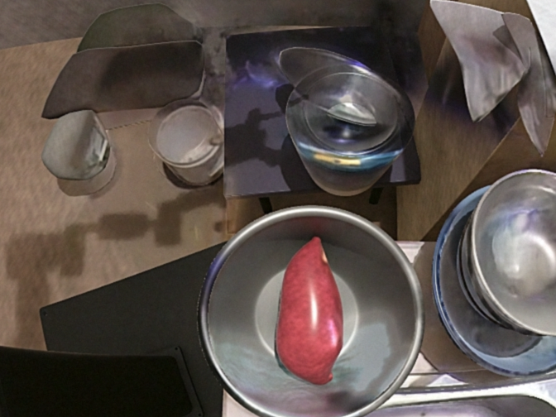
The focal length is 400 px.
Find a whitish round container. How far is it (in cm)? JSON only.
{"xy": [194, 160], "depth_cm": 119.9}
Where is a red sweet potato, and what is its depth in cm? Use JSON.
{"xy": [298, 338], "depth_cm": 23.4}
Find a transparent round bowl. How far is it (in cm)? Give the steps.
Location: (349, 148)
Opposite edges: (343, 55), (359, 193)
Apparent size = √((359 - 343)² + (193 - 55)²) = 139 px
Real size ≈ 33.0 cm
Distance from the camera = focal length · real size / apparent size = 400 · 33.0 / 139 = 95.0 cm
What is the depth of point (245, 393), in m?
0.212
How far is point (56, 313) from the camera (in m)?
0.856
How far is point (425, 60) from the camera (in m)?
1.493
